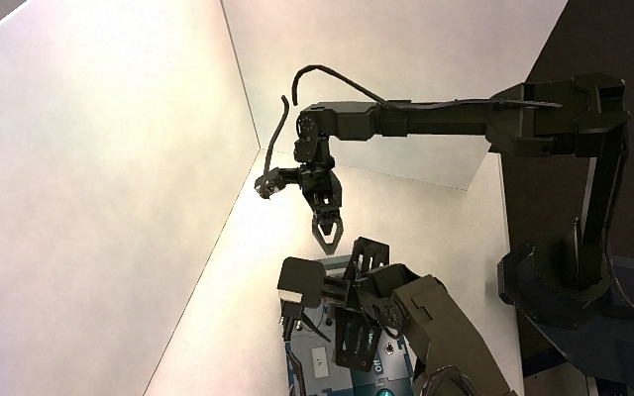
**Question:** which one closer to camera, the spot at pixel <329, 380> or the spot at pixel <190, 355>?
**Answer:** The spot at pixel <329, 380>.

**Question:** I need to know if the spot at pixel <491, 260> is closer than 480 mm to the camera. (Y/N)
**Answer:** N.

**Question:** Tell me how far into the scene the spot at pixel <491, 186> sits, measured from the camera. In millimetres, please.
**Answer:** 955 mm.

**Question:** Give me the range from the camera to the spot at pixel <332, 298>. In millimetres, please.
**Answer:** 392 mm.

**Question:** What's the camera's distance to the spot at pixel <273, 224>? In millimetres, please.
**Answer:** 917 mm.

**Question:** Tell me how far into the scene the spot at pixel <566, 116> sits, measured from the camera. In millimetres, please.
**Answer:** 399 mm.

